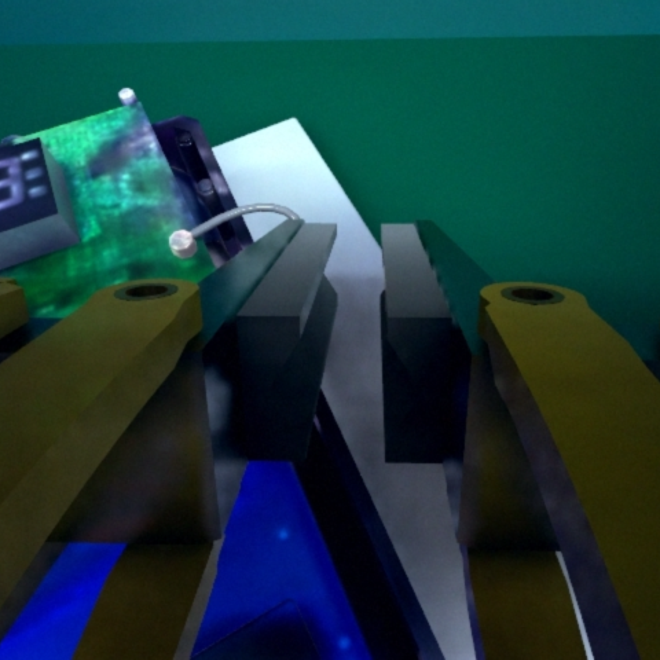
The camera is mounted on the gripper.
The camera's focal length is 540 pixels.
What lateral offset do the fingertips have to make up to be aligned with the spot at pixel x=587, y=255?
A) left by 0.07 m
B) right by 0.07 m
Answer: B)
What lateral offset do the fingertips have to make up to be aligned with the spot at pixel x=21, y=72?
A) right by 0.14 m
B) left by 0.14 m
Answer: B)
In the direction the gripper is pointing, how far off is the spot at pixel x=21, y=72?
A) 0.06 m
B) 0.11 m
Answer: B)
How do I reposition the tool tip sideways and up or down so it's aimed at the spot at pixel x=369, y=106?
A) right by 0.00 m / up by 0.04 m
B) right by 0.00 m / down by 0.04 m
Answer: A)
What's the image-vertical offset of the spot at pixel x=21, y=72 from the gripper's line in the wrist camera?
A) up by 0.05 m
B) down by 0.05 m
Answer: A)
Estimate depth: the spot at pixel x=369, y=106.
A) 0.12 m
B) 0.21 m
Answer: B)
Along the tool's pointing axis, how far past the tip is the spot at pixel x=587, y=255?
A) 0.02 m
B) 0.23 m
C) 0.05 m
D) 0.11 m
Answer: C)
